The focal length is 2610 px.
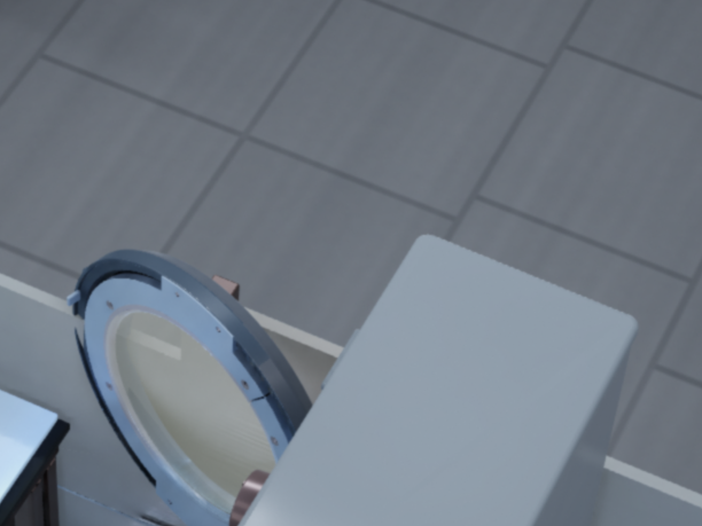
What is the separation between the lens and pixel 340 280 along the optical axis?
3255mm

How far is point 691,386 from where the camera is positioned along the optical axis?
10.435 ft

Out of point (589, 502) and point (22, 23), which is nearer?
point (589, 502)

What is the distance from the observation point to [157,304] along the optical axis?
173.2 cm

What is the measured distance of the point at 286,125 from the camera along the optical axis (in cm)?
341.4

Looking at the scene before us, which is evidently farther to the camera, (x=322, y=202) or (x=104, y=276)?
(x=322, y=202)

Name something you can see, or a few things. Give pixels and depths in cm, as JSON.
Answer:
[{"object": "washing machine door", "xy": [162, 337], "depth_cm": 175.7}]

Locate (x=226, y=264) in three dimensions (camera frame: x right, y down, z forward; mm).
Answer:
(-155, 1, 3261)

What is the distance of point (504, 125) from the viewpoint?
11.275ft

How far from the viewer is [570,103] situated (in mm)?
3468

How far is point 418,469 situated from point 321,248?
185.1 centimetres

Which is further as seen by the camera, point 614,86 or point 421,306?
point 614,86

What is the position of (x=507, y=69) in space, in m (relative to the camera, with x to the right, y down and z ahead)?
(0.210, -0.260, 3.502)

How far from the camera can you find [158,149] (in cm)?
337.5

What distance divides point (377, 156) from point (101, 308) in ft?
5.292

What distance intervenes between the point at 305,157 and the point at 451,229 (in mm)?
218

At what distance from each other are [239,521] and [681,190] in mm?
1988

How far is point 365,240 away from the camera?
329.9 centimetres
